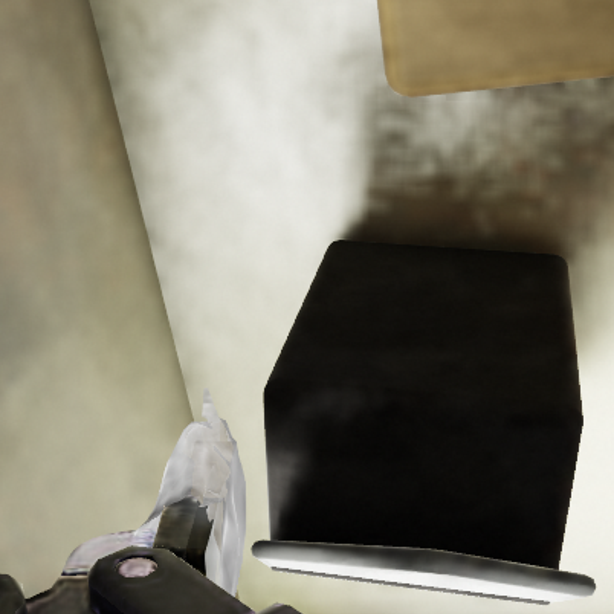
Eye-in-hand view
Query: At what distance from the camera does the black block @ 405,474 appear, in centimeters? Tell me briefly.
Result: About 17.9 cm.
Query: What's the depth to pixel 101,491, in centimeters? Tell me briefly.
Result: Somewhere near 21.9 cm.
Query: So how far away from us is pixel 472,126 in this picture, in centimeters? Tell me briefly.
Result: About 22.4 cm from the camera.
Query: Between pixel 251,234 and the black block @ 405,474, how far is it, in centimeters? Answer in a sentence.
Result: It's about 9.3 cm.
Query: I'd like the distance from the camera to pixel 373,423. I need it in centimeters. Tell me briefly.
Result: Approximately 17.6 cm.
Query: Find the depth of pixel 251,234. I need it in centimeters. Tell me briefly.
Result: Somewhere near 24.8 cm.
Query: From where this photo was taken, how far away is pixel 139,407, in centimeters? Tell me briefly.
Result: 24.3 cm.
